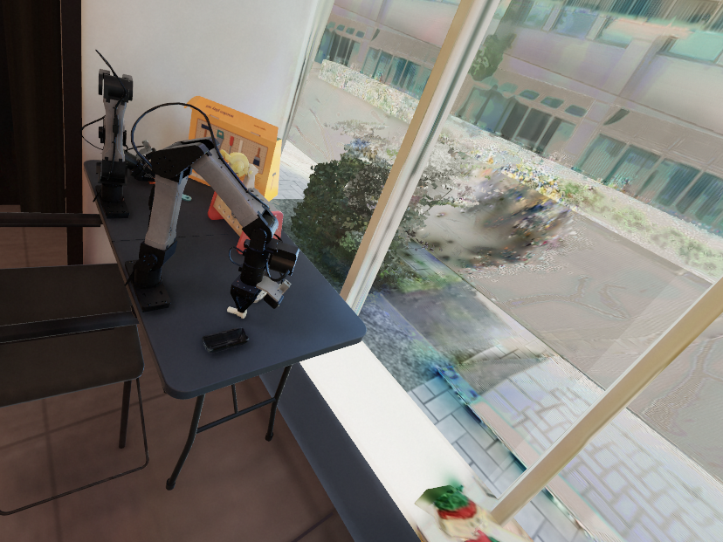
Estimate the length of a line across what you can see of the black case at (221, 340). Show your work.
Physical span ≈ 10.4 cm
Edge pixels: (204, 345), (246, 334)
Span in the image = sqrt((246 - 204)^2 + (345 - 334)^2) = 43 px
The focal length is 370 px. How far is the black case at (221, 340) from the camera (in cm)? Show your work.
Depth = focal length * physical span / span in the image = 370 * 10.4 / 43 = 89.5 cm
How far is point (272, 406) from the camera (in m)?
1.389
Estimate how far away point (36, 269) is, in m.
1.298
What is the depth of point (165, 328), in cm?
91.7
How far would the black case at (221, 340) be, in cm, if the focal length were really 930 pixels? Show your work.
Depth = focal length * physical span / span in the image = 930 * 10.4 / 43 = 224.9 cm
